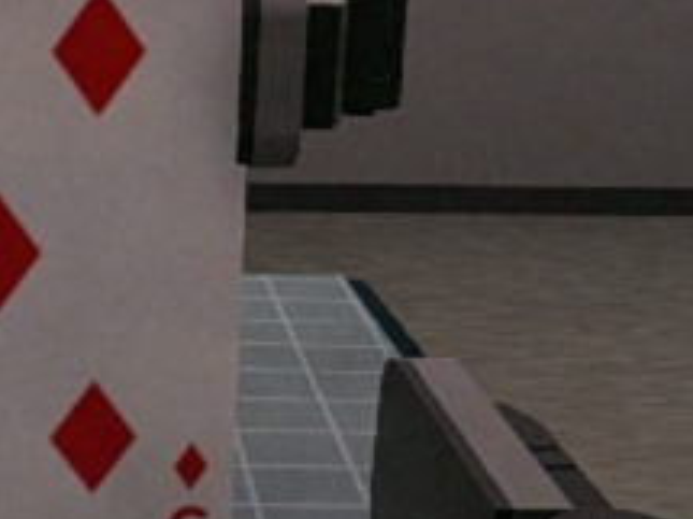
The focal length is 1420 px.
Give the depth of the playing card at (x=4, y=285) relative to the camera. Give it in cm. Answer: 15.2 cm
how about the point at (x=146, y=407), is it farther than 7 cm from the camera Answer: yep
Estimate depth: the point at (x=404, y=346). Give it in cm. Answer: 78.9 cm
I need to know: is the point at (x=153, y=227) over 6.6 cm from the camera? Answer: yep
